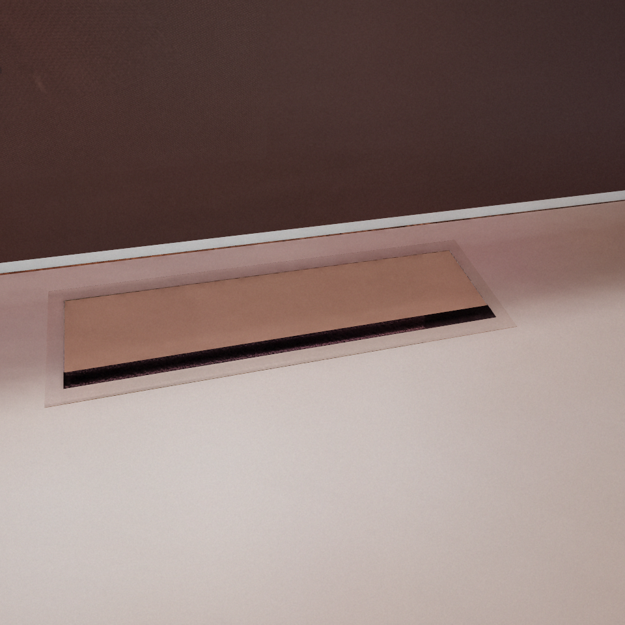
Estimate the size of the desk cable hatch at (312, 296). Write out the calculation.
Real size ≈ 36.8 cm
Edge pixels: (64, 336), (465, 273)
Size in the image = sqrt((465 - 64)^2 + (336 - 273)^2) = 406 px
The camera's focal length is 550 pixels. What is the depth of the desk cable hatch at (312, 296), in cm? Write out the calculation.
Distance from the camera = focal length * real size / size in the image = 550 * 36.8 / 406 = 49.9 cm
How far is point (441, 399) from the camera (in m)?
0.426
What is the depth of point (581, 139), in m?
0.537
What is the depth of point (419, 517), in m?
0.360
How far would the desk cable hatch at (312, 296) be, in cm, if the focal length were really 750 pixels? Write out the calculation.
Distance from the camera = focal length * real size / size in the image = 750 * 36.8 / 406 = 68.0 cm
